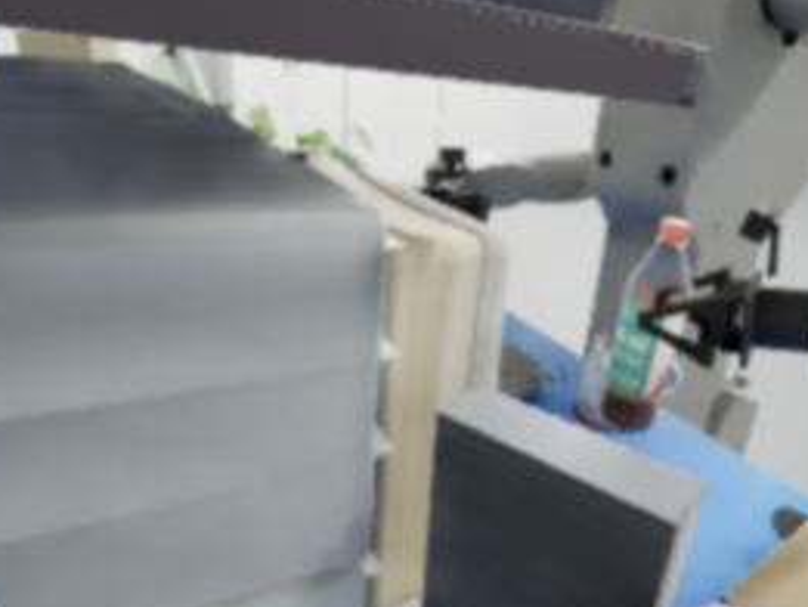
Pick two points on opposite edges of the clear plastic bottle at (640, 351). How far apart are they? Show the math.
Actual span: about 20.6 cm
Opposite edges: (618, 432), (672, 242)
Span in pixels = sqrt((672 - 618)^2 + (432 - 242)^2) = 198 px
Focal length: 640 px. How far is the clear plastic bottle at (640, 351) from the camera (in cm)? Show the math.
Distance = focal length * actual span / span in pixels = 640 * 20.6 / 198 = 66.6 cm
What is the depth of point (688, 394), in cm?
102.9
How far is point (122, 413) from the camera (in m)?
0.24
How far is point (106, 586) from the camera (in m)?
0.27
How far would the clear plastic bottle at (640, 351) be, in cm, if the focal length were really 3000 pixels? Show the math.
Distance = focal length * actual span / span in pixels = 3000 * 20.6 / 198 = 312.1 cm
